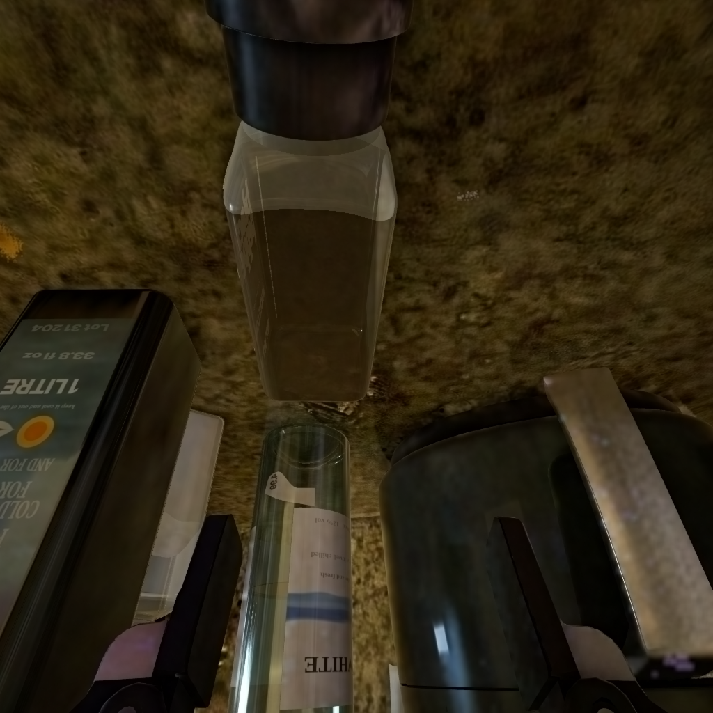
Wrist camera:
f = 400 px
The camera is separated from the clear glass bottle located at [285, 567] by 25.9 centimetres.
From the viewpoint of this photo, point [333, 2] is 8.4 centimetres away.
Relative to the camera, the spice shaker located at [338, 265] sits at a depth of 13.6 centimetres.
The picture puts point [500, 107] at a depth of 14.9 centimetres.
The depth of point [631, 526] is 17.1 centimetres.
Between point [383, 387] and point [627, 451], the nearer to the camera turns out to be point [627, 451].
